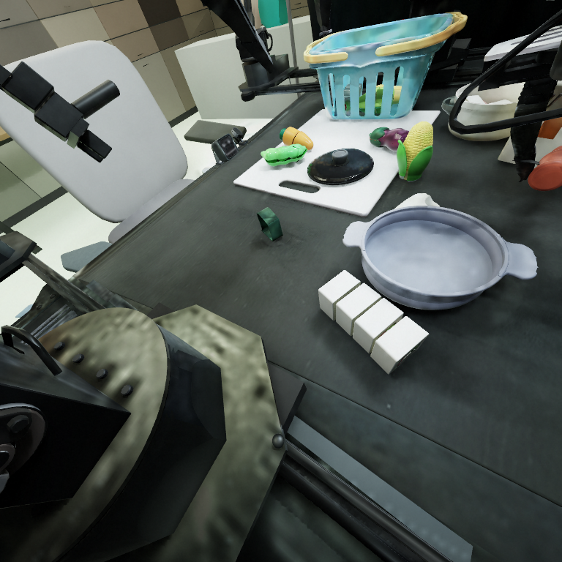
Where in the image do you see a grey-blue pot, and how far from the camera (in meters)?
(424, 246), 0.265 meters

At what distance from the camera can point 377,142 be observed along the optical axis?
1.367ft

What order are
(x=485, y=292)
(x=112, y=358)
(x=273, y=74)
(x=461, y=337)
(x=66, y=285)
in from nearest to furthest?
(x=112, y=358)
(x=461, y=337)
(x=485, y=292)
(x=66, y=285)
(x=273, y=74)

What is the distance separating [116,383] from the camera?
121mm

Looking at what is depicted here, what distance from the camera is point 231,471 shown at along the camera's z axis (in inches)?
5.85

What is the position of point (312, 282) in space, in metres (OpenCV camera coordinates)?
(0.039, 0.002, 0.280)

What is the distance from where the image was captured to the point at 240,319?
0.882ft

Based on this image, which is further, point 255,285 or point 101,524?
point 255,285

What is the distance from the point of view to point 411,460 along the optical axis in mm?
168

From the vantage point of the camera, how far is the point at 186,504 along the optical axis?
13.9 cm

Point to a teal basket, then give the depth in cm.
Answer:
[337, 54], 42.3 cm

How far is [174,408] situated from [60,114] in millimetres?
494

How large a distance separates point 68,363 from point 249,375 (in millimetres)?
115

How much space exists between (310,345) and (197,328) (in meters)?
0.114

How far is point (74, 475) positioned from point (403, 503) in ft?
0.631

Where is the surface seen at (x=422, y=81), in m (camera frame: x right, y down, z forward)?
(0.277, -0.390, 0.446)

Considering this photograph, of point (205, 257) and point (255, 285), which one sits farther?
point (205, 257)

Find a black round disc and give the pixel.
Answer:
[328, 167]

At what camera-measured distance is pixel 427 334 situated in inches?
7.14

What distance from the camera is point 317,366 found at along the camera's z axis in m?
0.220
